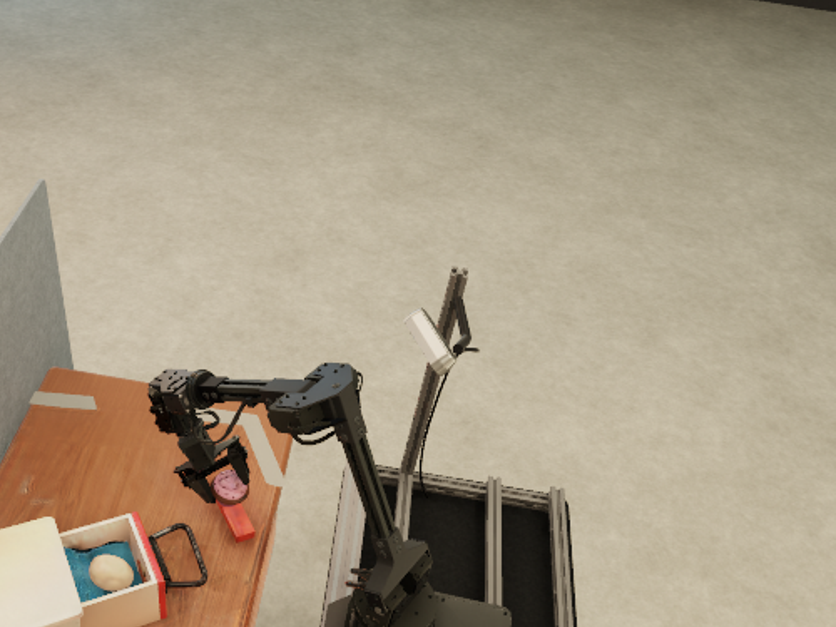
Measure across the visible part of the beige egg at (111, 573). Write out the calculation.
Actual size ~ 5.4 cm
Endpoints: (89, 573), (133, 573)
Apparent size = 133 - 89 = 44 px
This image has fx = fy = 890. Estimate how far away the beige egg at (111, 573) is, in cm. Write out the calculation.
Depth = focal length * actual size / apparent size = 890 * 5.4 / 44 = 109.2 cm
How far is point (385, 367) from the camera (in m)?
2.48
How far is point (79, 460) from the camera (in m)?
1.30
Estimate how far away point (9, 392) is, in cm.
128.3
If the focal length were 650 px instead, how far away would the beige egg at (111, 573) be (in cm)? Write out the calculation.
Depth = focal length * actual size / apparent size = 650 * 5.4 / 44 = 79.8 cm
